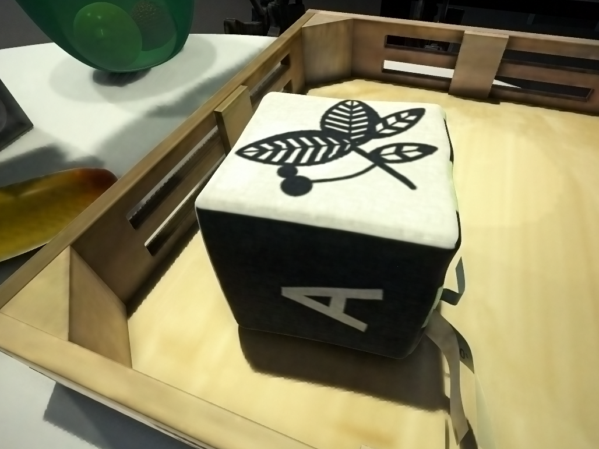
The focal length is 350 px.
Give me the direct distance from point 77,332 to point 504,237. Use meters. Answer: 0.195
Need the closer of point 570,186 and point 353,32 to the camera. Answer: point 570,186
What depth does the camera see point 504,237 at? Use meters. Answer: 0.182
